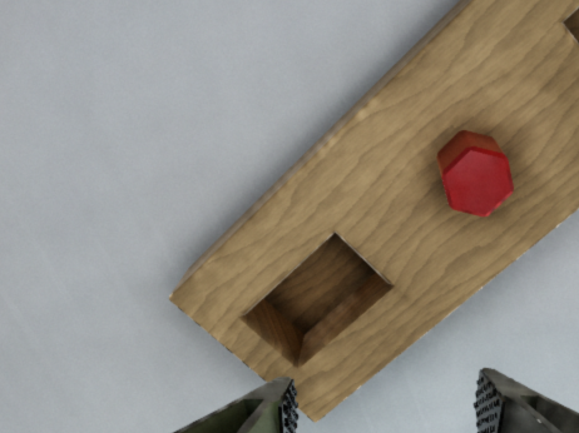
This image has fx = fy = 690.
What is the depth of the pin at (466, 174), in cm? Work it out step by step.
Physical span ≈ 1.7 cm
Opposite edges: (442, 181), (508, 164)
Span in the image = √((508 − 442)² + (181 − 164)²) = 68 px
Distance from the camera = focal length × physical span ÷ span in the image = 690 × 1.7 ÷ 68 = 17.2 cm
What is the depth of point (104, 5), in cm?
20.1
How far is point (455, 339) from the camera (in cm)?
24.7
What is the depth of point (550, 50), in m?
0.18
